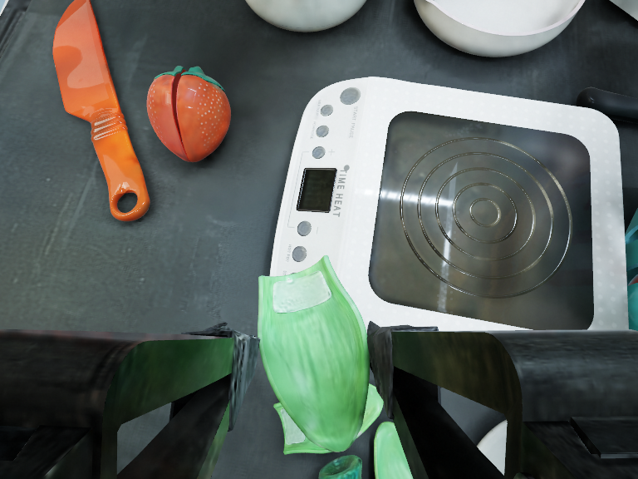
**Question:** which one is more distant the red strawberry at pixel x=201, y=138 or the husk leaf at pixel x=332, y=400
**Answer:** The red strawberry

**Question:** Is the toy knife at pixel x=92, y=80 less than 10 centimetres from the camera?
**Answer:** No

**Question:** Report the depth difference of the spot at x=444, y=311 with respect to the spot at x=420, y=471. [centimeters]
**Answer:** 10.0 centimetres

**Question:** What depth does the camera see the spot at x=507, y=150 at? [centimeters]
**Answer:** 19.4 centimetres

**Question:** I want the one farther from the camera, the spot at x=221, y=462 or the spot at x=188, y=51.
**Answer:** The spot at x=188, y=51

